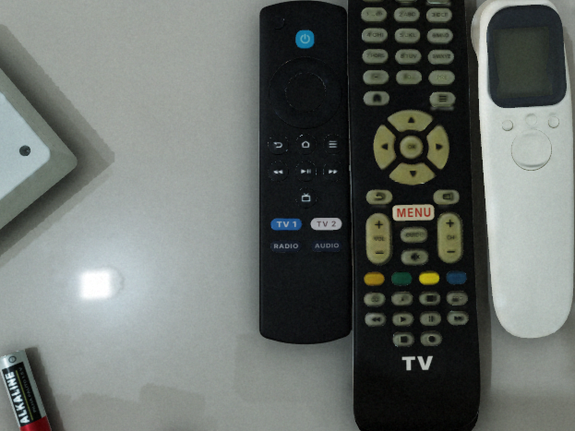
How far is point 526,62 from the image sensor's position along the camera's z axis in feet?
0.619

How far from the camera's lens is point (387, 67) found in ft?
0.684

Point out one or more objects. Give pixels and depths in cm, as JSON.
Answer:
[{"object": "white thermometer", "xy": [538, 277], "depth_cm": 19.6}, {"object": "small black remote", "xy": [291, 273], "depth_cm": 21.1}, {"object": "large black remote", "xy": [436, 256], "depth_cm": 20.3}]

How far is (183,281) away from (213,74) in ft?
0.307

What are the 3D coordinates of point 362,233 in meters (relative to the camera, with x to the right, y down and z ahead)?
(0.032, 0.007, 0.207)

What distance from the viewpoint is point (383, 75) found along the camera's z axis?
207mm

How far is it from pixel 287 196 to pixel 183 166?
0.054 meters

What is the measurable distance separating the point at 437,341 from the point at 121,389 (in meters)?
0.138

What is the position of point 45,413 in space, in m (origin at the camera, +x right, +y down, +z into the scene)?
(-0.100, 0.084, 0.234)

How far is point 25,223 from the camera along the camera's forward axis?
24.2 cm

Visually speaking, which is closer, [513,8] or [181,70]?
[513,8]

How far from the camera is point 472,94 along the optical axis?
224 millimetres

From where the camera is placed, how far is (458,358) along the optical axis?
7.92 inches

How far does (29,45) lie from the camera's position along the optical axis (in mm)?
246

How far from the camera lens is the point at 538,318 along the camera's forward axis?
0.198m

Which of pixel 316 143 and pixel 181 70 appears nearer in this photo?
pixel 316 143

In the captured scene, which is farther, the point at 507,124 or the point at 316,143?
the point at 316,143

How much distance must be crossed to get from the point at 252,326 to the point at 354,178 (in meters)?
0.080
